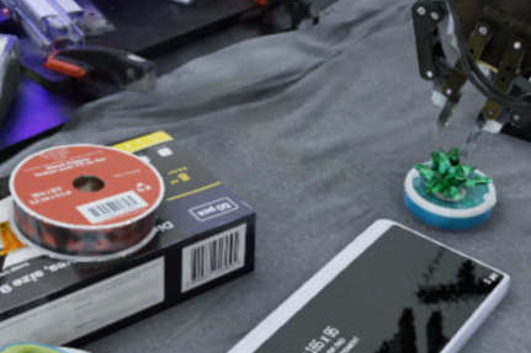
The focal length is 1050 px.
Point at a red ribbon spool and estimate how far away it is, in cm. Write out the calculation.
Position in the image: (81, 223)
Edge pixels: (13, 198), (157, 207)
Size in the image = sqrt((157 - 13)^2 + (207 - 198)^2) = 144 px
True size ≈ 9.0 cm
Depth = focal length * true size / size in the image = 1050 * 9.0 / 144 = 65.6 cm
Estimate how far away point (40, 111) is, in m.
0.930
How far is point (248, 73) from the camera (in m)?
1.022
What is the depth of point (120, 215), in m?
0.684
